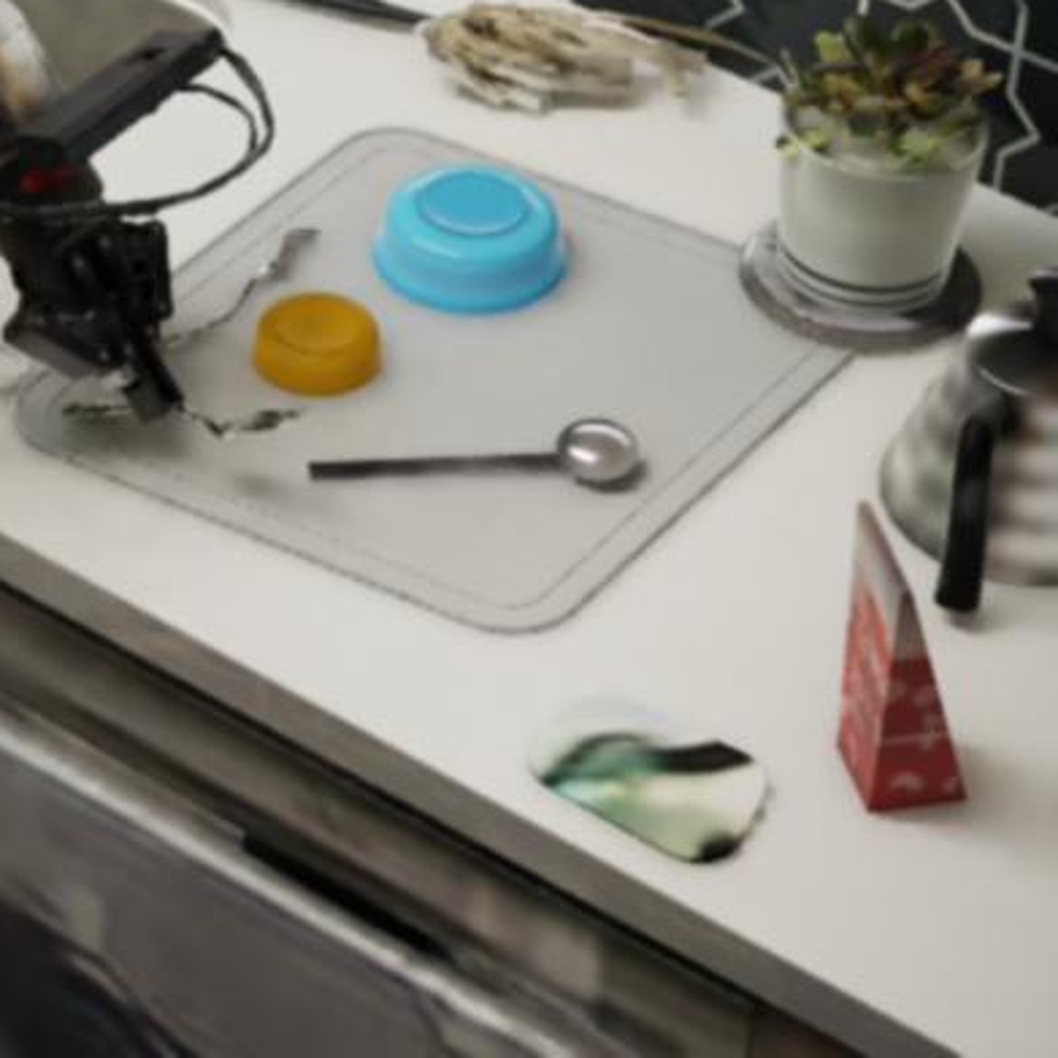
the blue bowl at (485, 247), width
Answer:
approx. 0.11 metres
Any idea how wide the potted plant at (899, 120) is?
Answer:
approx. 0.11 metres
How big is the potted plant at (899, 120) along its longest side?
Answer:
approx. 0.17 metres
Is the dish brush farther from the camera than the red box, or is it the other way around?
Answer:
the dish brush
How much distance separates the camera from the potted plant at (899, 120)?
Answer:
approx. 2.84 metres
